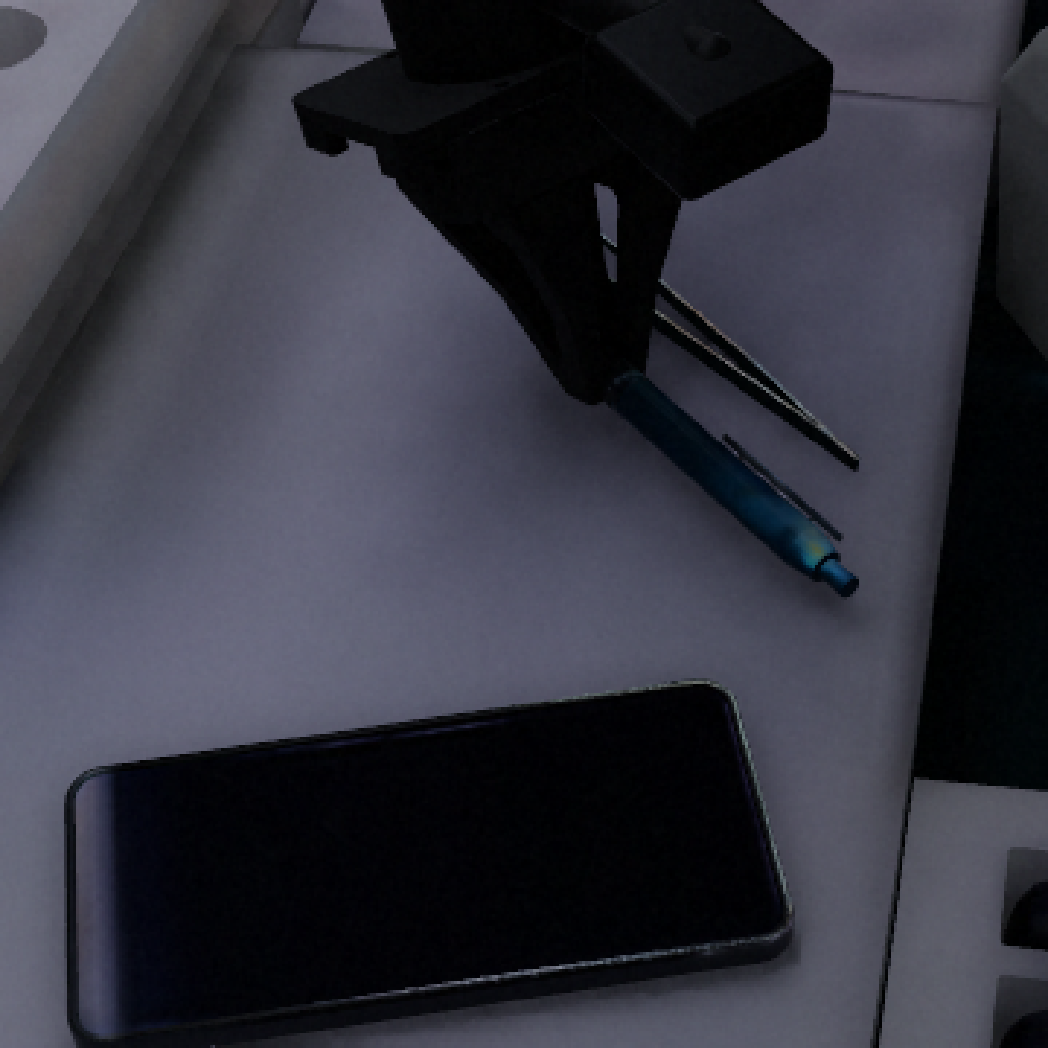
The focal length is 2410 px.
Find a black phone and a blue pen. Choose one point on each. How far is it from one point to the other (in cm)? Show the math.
Black phone: at (344, 889), depth ≈ 54.9 cm
Blue pen: at (630, 406), depth ≈ 64.2 cm
Gap across the image ≈ 13.4 cm
Depth gap = 64.2 − 54.9 = 9.3 cm
Total distance = √(gap across the image² + depth gap²) = √(13.4² + 9.3²) = 16.3 cm
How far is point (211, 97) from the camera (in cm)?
78.9
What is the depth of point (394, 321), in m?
0.703
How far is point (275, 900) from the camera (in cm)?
54.8
